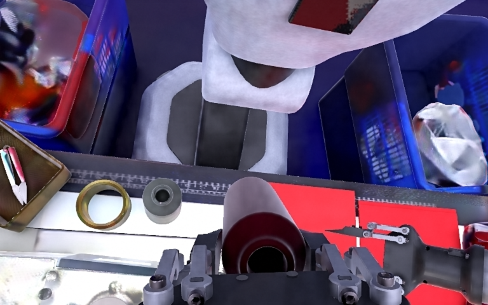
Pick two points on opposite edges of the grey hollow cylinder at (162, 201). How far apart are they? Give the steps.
True size ≈ 5.2 cm
Endpoints: (143, 201), (181, 201)
Apparent size = 181 - 143 = 38 px
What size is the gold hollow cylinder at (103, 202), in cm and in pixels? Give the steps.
True size ≈ 7.9 cm
Endpoints: (103, 179), (103, 230)
Apparent size = 230 - 179 = 51 px
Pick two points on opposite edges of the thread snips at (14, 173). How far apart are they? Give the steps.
True size ≈ 10.4 cm
Endpoints: (5, 145), (24, 203)
Apparent size = sqrt((24 - 5)^2 + (203 - 145)^2) = 61 px
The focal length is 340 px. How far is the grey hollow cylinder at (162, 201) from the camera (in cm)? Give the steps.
Distance = focal length * true size / apparent size = 340 * 5.2 / 38 = 46.5 cm
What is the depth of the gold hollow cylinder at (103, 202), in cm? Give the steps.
Distance = focal length * true size / apparent size = 340 * 7.9 / 51 = 52.7 cm
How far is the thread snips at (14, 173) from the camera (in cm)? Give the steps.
Distance = focal length * true size / apparent size = 340 * 10.4 / 61 = 58.0 cm
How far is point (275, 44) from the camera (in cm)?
37.7
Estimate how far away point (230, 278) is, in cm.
13.5
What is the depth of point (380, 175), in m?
1.056
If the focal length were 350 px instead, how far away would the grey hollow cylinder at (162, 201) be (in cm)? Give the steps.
Distance = focal length * true size / apparent size = 350 * 5.2 / 38 = 47.9 cm
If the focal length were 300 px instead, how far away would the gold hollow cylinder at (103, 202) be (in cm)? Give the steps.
Distance = focal length * true size / apparent size = 300 * 7.9 / 51 = 46.5 cm
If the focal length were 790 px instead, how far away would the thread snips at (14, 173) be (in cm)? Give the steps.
Distance = focal length * true size / apparent size = 790 * 10.4 / 61 = 134.7 cm
